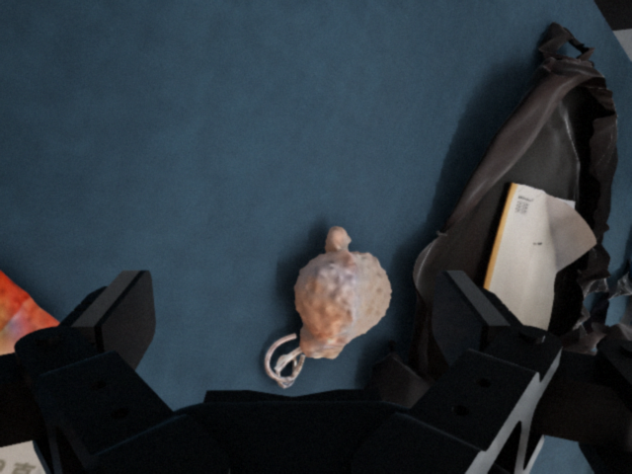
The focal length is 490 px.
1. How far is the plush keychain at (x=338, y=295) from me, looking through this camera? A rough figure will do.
28 cm
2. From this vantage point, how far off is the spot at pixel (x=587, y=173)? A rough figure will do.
55 cm
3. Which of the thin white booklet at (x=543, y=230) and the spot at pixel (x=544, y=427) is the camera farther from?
the thin white booklet at (x=543, y=230)
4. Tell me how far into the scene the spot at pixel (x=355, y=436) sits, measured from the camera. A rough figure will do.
8 cm
